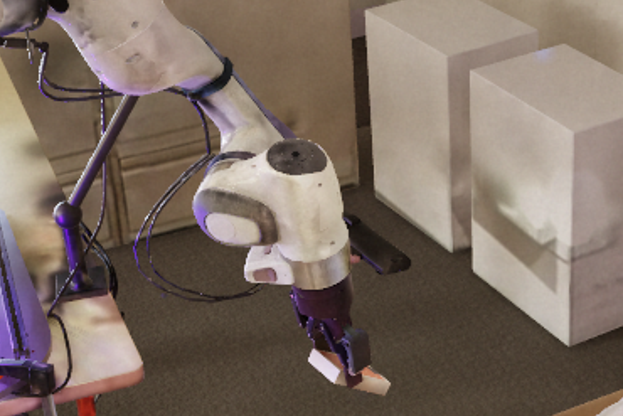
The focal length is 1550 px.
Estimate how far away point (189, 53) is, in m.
1.779
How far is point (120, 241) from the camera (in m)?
3.791
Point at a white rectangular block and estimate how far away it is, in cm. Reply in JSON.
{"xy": [603, 234], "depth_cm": 327.1}
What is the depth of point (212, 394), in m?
3.238
